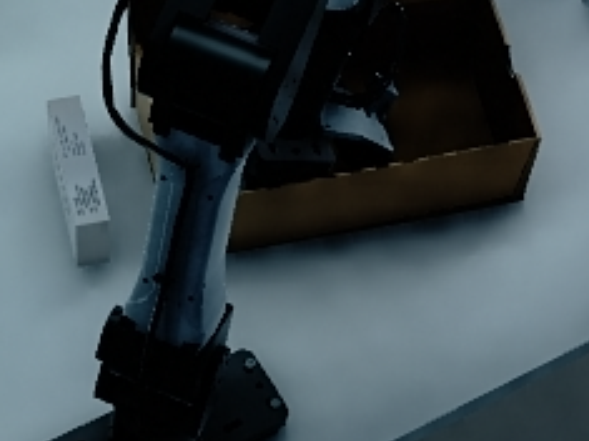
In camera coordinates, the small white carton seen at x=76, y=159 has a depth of 191 centimetres.
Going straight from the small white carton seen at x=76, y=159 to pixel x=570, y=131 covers 42 centimetres.
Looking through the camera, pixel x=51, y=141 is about 196 centimetres away.
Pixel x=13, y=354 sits 189 centimetres from the camera.
